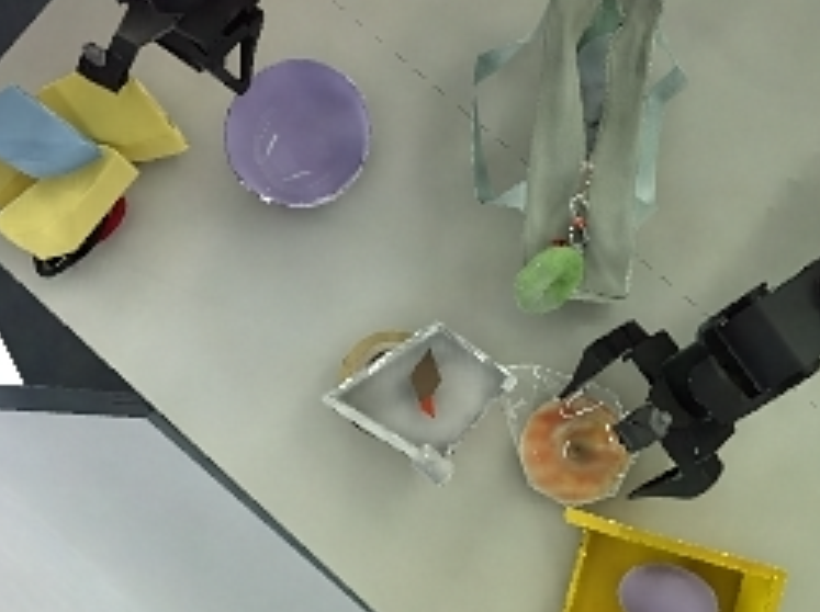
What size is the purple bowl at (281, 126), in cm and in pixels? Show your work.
Real size: about 13.2 cm
Edges: (223, 133), (372, 133)
Size in pixels = 372 - 223 = 149 px
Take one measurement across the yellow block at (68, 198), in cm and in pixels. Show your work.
Real size: about 12.3 cm
Edges: (21, 246), (116, 151)
Size in pixels = sqrt((116 - 21)^2 + (246 - 151)^2) = 134 px
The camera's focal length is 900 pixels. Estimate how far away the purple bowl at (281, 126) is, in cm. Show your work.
Distance = focal length * real size / size in pixels = 900 * 13.2 / 149 = 79.7 cm
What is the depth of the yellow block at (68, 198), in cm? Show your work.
Distance = focal length * real size / size in pixels = 900 * 12.3 / 134 = 82.6 cm
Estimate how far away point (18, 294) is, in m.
1.68
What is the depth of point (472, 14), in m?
0.84
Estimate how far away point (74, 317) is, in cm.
86.3
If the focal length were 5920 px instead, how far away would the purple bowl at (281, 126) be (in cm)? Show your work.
Distance = focal length * real size / size in pixels = 5920 * 13.2 / 149 = 524.5 cm
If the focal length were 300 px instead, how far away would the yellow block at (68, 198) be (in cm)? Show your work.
Distance = focal length * real size / size in pixels = 300 * 12.3 / 134 = 27.5 cm
